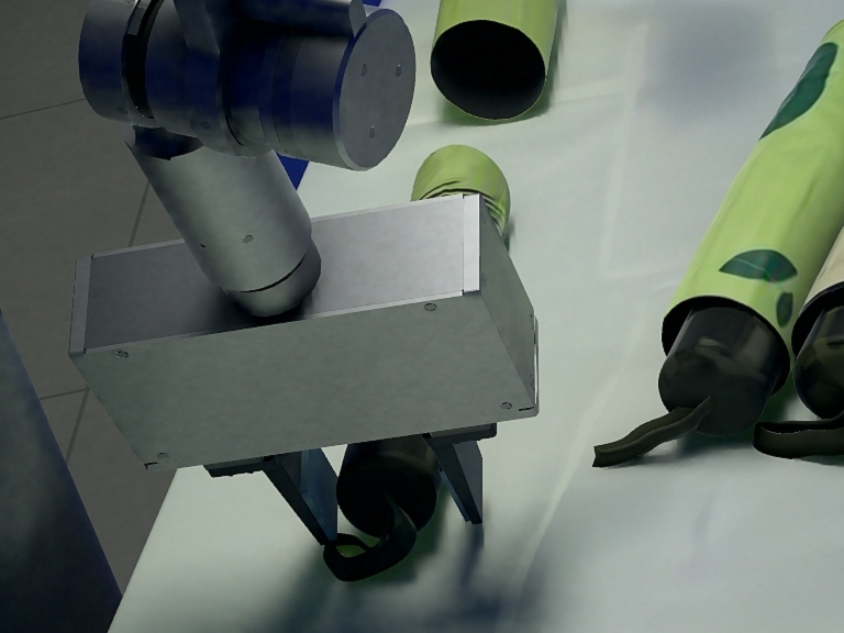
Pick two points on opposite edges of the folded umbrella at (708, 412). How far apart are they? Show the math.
Real size ≈ 3.8 cm
Edge pixels: (658, 377), (738, 433)
Size in the image = √((738 - 658)² + (433 - 377)²) = 98 px
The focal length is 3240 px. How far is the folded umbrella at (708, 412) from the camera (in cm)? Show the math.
Distance = focal length × real size / size in the image = 3240 × 3.8 / 98 = 125.6 cm
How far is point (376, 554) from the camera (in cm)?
125.2
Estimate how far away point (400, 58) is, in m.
1.008
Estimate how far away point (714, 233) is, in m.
1.296
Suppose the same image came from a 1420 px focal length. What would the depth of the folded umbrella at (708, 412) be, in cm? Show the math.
Distance = focal length × real size / size in the image = 1420 × 3.8 / 98 = 55.1 cm
